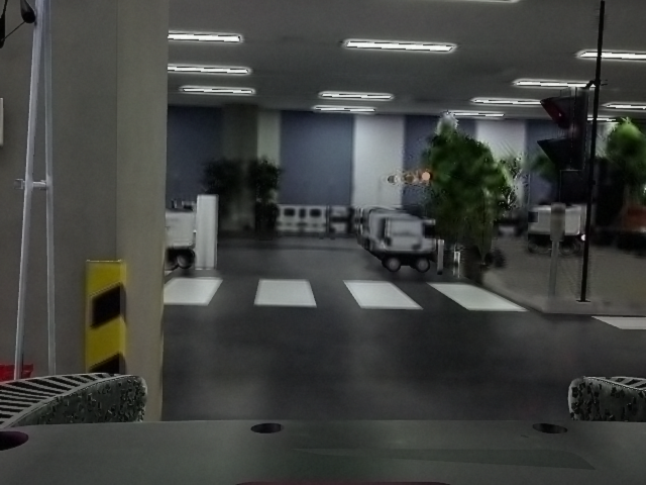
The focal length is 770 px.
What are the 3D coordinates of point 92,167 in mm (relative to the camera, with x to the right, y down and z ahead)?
(-600, -195, 2005)

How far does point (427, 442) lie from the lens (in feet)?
0.206

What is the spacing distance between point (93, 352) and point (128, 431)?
6.776 ft

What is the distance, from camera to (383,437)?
6.4 centimetres

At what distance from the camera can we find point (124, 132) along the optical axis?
6.844 ft

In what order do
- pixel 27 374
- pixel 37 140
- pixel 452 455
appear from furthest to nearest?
1. pixel 37 140
2. pixel 27 374
3. pixel 452 455

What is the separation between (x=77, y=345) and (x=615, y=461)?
2.105 m

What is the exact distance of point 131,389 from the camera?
0.527ft

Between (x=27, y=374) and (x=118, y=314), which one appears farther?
(x=118, y=314)

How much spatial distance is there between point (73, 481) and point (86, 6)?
2.102 m

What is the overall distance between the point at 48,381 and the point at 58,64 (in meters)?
1.999

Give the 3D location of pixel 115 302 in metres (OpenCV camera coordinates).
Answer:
(-0.544, 0.157, 2.021)

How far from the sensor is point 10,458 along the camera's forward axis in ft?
0.193

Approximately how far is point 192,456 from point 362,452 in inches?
0.52

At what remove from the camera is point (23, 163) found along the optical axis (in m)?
1.998

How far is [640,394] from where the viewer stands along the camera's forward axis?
139mm

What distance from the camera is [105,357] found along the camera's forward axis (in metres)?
2.030

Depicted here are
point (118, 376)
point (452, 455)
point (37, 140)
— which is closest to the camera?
point (452, 455)

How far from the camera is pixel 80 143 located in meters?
1.999

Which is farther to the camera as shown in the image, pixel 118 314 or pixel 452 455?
pixel 118 314

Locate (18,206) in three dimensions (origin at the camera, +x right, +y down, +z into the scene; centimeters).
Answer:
(-79.1, -9.3, 200.5)

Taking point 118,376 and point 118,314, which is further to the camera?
point 118,314

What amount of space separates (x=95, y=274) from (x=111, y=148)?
33.1 centimetres
